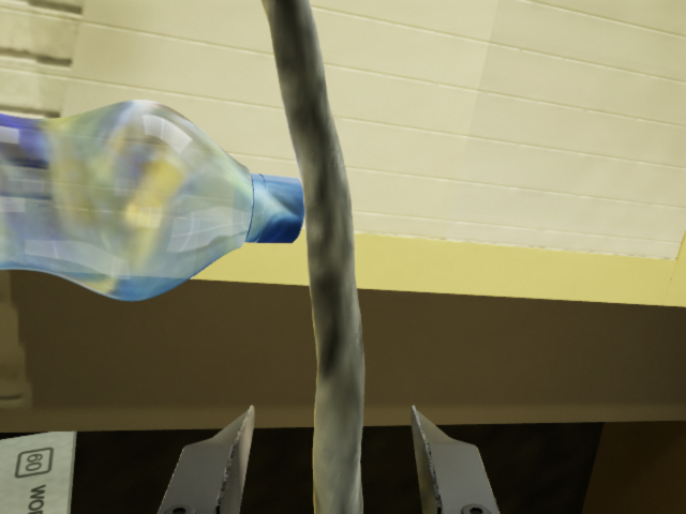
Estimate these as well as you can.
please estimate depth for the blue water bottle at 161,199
25cm.

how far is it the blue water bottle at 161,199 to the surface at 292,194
6cm.

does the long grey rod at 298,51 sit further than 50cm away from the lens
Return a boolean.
False

